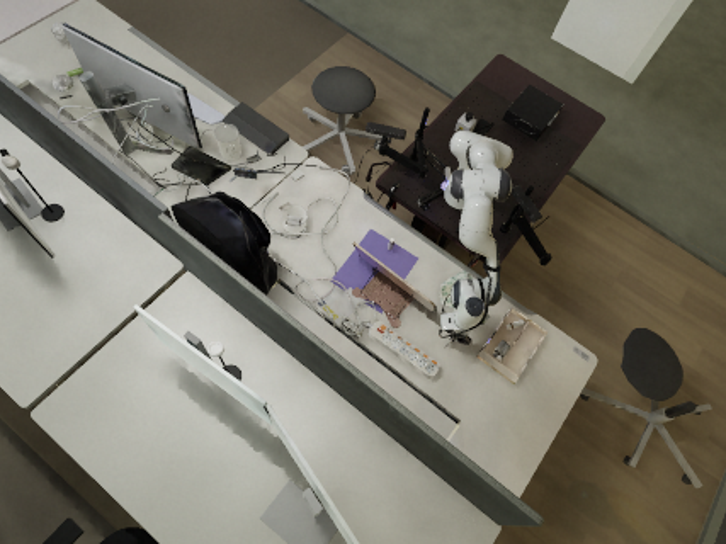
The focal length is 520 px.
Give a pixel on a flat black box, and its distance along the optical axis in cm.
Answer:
[186, 165], 239.4 cm

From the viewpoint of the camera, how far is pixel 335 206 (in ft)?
7.837

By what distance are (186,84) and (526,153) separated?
1.752 meters

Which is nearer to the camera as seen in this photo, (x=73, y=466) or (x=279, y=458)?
(x=279, y=458)

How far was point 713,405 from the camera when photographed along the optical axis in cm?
291.2

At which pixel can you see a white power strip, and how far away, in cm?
(395, 339), 210.0 cm

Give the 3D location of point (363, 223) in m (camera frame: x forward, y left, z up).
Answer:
(2.383, 0.000, 0.221)

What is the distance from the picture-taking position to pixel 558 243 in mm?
3295

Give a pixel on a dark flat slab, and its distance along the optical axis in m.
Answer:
(255, 131), 2.493 m

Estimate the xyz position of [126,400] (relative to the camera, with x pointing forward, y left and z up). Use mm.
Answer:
(1948, 877, -476)

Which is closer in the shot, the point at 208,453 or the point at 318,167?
the point at 208,453

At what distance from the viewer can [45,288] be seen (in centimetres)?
211.1

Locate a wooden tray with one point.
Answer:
(510, 362)

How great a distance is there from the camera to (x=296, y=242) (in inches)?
90.89

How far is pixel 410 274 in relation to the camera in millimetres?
2290

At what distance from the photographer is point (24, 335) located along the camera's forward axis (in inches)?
79.51

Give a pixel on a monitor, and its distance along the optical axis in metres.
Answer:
(130,77), 2.162 metres

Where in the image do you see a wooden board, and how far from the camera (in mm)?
(395, 289), 2244 mm

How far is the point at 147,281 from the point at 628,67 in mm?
2670

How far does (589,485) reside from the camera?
2659mm

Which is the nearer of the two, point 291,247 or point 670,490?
point 291,247

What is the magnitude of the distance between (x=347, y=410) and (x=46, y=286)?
1.307 m

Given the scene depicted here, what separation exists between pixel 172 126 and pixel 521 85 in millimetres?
1821
